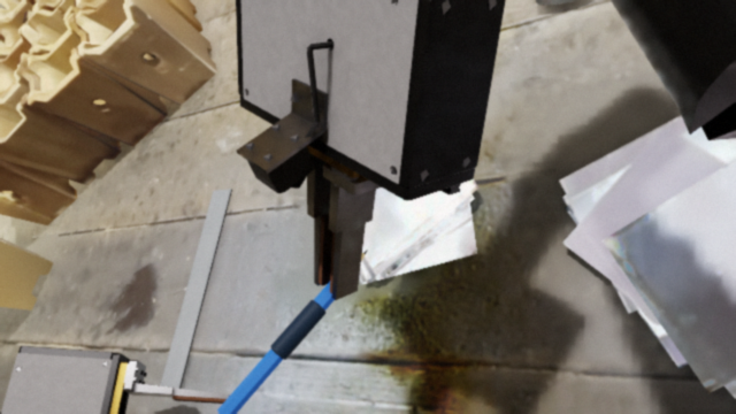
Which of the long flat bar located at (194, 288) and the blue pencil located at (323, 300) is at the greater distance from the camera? The long flat bar, by depth.
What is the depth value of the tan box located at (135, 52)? I'd estimate 0.752m.
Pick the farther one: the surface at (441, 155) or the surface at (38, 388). My answer is the surface at (38, 388).
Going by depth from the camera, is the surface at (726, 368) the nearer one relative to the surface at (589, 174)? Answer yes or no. yes
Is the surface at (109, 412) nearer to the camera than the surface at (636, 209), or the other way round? The surface at (636, 209) sits closer.
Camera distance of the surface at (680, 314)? It's about 0.384m away.
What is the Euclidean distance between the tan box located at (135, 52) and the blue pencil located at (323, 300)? It's about 0.544m.
